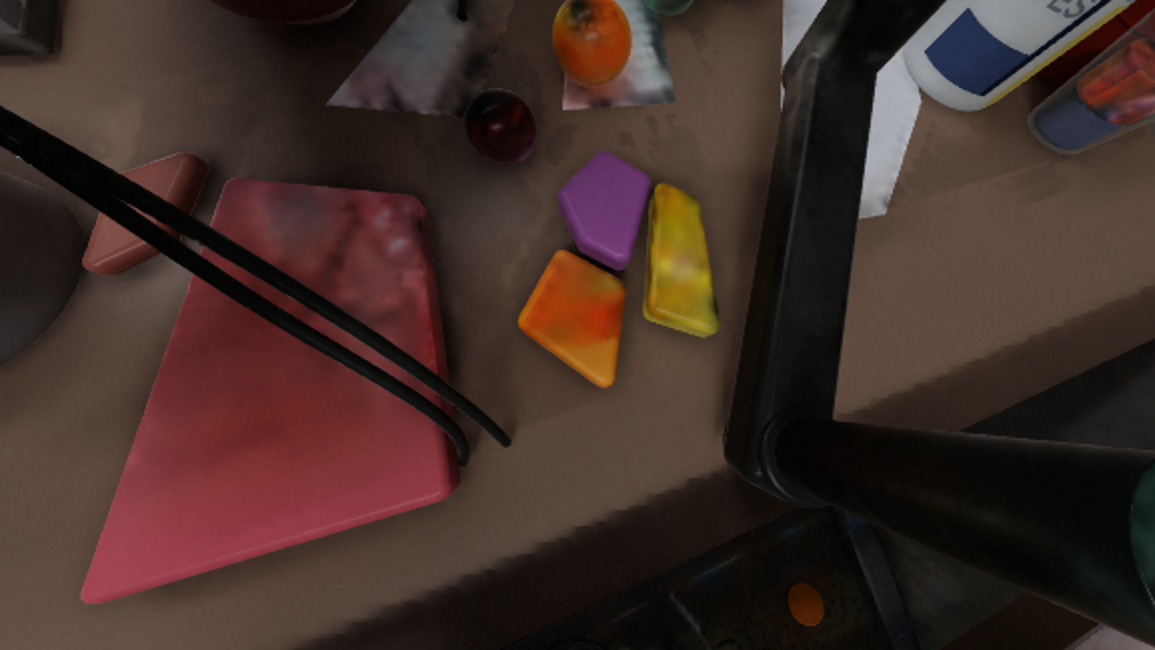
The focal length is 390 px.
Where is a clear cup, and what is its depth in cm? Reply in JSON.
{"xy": [1083, 105], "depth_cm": 33.0}
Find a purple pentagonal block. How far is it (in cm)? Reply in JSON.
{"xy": [603, 217], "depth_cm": 24.6}
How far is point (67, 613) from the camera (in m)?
0.176
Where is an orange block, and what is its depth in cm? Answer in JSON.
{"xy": [587, 339], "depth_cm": 22.8}
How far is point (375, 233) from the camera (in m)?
0.221
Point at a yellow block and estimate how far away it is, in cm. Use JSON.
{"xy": [675, 233], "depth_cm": 25.1}
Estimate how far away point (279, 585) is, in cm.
19.0
